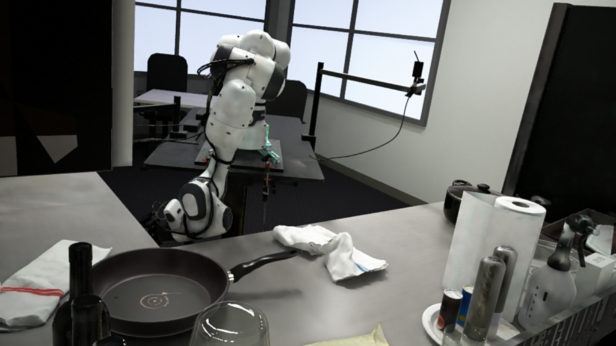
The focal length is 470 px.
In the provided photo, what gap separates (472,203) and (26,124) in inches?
41.33

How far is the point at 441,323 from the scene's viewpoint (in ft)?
3.518

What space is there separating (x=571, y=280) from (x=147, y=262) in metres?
1.001

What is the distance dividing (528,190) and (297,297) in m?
1.358

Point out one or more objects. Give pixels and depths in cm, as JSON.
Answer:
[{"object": "white towel", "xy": [339, 268], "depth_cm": 124.2}, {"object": "dark frying pan", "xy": [145, 304], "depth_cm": 102.9}, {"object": "black shaker", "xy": [451, 307], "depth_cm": 105.2}, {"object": "spray bottle", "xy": [539, 300], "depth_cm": 109.3}, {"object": "steel grinder", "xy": [479, 300], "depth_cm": 96.7}]

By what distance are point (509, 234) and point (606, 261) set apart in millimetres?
275

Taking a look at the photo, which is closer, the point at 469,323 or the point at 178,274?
the point at 469,323

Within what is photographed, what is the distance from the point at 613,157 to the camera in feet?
5.833

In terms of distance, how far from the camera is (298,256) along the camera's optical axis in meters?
1.350

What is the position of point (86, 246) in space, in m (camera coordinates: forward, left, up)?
(0.634, 0.297, -0.099)

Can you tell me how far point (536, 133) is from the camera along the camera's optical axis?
6.567 feet

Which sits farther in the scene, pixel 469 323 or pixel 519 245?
pixel 519 245

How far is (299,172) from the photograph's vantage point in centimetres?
166.5

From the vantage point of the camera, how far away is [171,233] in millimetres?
1424

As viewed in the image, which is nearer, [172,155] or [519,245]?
[519,245]

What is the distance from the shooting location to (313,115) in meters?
2.156

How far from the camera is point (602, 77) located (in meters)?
1.788

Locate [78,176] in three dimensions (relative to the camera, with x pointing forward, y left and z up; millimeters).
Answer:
(1748, 851, -14)
